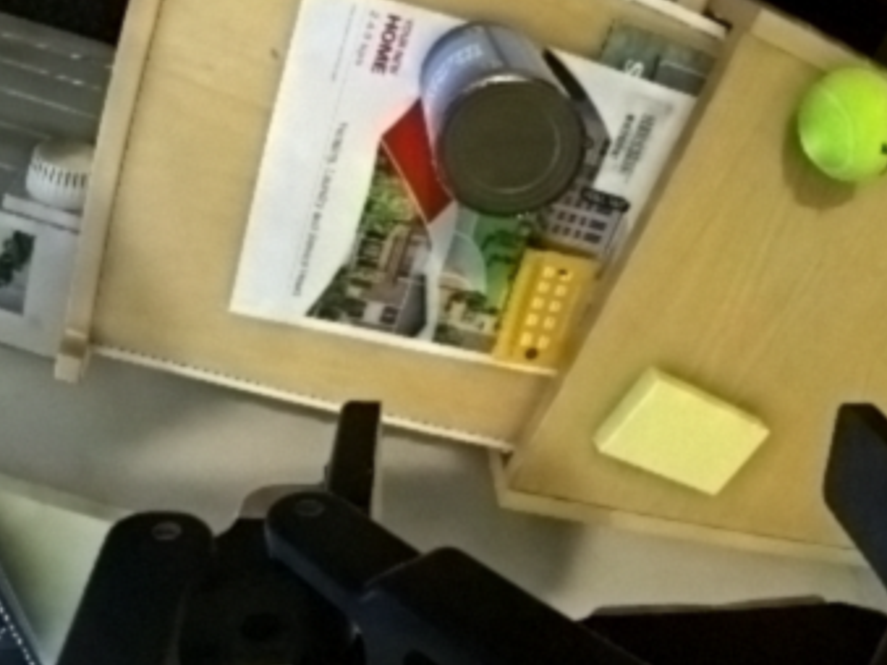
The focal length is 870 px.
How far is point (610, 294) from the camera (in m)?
0.553
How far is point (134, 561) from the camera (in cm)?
9.6
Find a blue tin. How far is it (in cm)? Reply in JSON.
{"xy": [514, 155], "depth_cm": 41.0}
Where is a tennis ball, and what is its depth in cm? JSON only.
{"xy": [851, 116], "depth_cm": 43.7}
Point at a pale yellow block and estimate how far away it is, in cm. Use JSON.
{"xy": [689, 425], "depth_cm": 59.3}
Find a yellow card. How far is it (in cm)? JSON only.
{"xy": [537, 284], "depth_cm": 57.4}
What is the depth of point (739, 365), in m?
0.597
